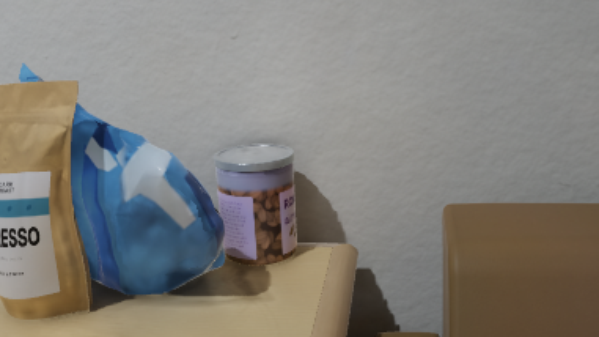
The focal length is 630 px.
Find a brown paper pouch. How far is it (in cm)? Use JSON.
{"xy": [14, 227], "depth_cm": 51.6}
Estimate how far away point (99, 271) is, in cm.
61.4
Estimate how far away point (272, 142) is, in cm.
72.4
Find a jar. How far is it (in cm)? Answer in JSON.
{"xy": [244, 194], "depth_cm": 63.7}
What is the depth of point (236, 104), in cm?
71.4
